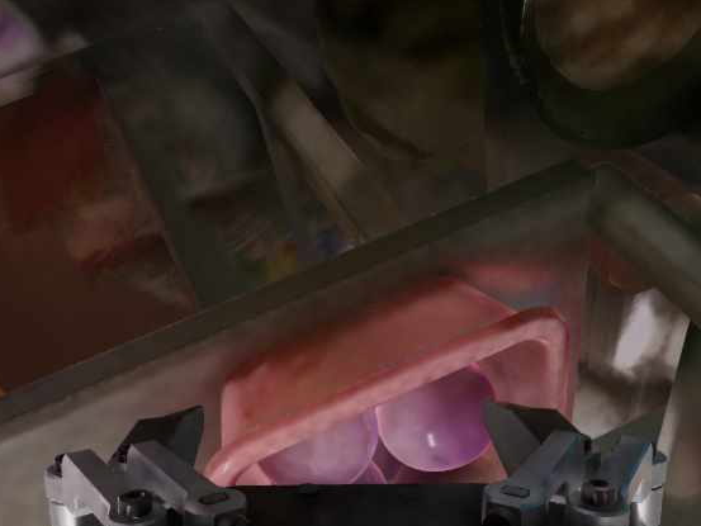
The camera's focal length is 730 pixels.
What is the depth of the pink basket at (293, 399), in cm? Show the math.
True span ~ 18.4 cm
Opposite edges: (220, 411), (570, 330)
Span in pixels = sqrt((570 - 220)**2 + (411 - 330)**2) = 359 px
Depth = focal length * true span / span in pixels = 730 * 18.4 / 359 = 37.4 cm
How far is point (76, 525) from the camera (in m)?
0.159
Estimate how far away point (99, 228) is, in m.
0.731
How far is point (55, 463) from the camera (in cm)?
15.8
